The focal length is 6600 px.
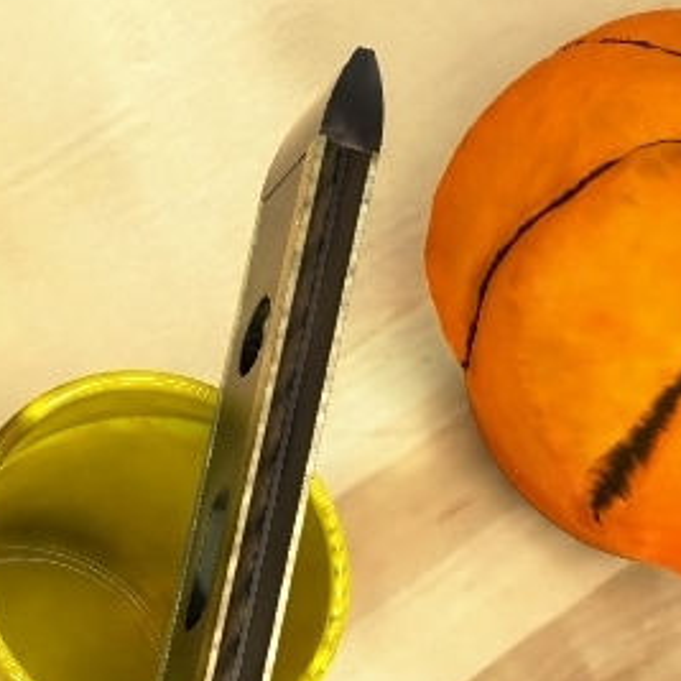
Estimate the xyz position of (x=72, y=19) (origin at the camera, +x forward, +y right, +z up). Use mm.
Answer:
(1553, -63, 75)

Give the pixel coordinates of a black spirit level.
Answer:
(307, 335)

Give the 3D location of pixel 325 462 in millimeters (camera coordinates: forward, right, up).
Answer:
(1534, -4, -28)

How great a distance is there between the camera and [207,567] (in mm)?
1388

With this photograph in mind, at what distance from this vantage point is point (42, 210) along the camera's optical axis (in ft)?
5.031

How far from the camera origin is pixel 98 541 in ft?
4.905

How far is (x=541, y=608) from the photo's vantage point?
1.539m

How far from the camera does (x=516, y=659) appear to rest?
153.3cm

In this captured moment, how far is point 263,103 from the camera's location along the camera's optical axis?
1561mm

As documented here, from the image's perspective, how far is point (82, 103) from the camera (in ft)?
5.073

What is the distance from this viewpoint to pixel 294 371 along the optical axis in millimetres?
1381
